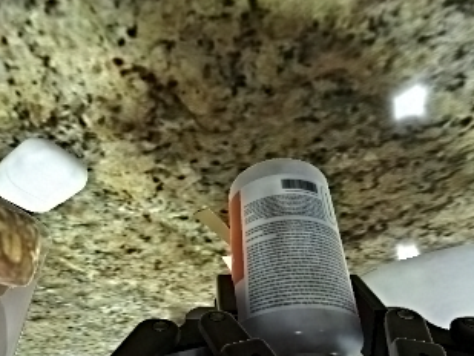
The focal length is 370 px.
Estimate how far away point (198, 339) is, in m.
0.119
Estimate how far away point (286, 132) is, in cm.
22.1
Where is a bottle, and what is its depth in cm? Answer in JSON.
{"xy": [292, 223], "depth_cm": 14.9}
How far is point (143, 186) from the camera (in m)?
0.261
